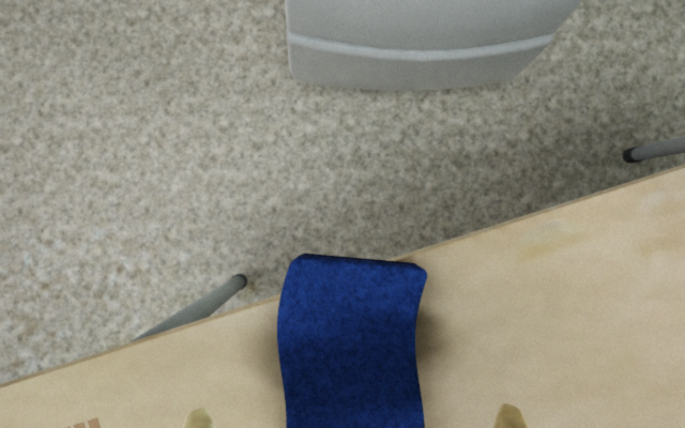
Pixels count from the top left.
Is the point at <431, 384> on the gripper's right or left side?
That's right.

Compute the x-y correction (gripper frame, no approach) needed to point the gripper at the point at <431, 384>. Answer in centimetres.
Go 4.3 centimetres right and 2.4 centimetres down.

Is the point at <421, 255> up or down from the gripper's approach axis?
Move the gripper up.

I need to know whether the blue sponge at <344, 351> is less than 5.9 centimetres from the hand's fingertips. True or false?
true

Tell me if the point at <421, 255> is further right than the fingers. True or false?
true

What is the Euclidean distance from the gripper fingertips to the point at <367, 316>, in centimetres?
I estimate 3.5 centimetres.

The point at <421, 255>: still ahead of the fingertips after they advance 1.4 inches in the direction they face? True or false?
true

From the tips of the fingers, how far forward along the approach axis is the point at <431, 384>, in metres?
Approximately 0.038 metres.

